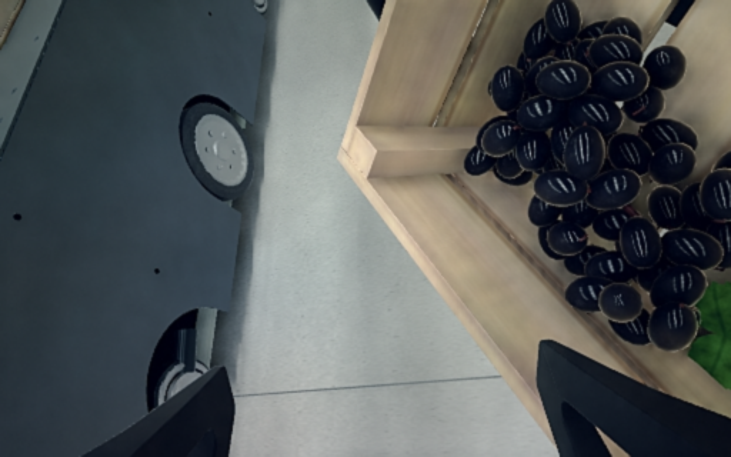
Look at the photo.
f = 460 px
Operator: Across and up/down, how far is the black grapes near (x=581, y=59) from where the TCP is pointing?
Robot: right 11.7 centimetres, then up 6.2 centimetres
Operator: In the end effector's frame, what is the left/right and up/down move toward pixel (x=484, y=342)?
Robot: right 5.1 centimetres, then down 5.1 centimetres
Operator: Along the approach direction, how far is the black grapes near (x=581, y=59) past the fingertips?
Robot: roughly 17.4 centimetres
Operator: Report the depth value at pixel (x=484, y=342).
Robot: roughly 20.9 centimetres
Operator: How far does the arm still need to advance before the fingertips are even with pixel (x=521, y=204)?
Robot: roughly 19.8 centimetres
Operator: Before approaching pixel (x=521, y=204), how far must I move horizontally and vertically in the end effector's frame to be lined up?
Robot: right 10.5 centimetres, then down 3.2 centimetres
